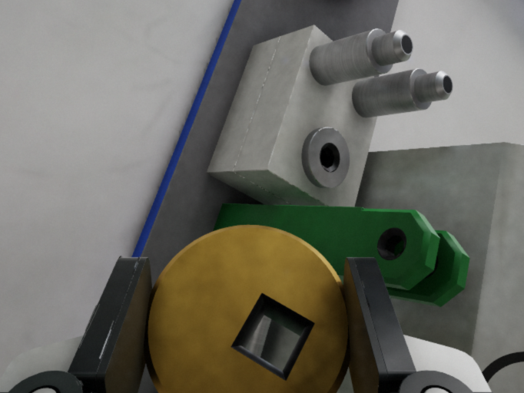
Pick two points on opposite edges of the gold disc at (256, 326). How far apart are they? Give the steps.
Actual size ≈ 4.6 cm
Edges: (145, 326), (348, 326)
Apparent size = 348 - 145 = 203 px
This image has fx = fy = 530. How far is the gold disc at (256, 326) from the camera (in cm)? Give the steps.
Depth = focal length * actual size / apparent size = 530 * 4.6 / 203 = 12.0 cm
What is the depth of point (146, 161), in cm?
23.0
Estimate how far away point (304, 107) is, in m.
0.222
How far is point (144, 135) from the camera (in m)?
0.230
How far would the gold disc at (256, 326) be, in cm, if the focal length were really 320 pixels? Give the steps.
Depth = focal length * actual size / apparent size = 320 * 4.6 / 203 = 7.3 cm
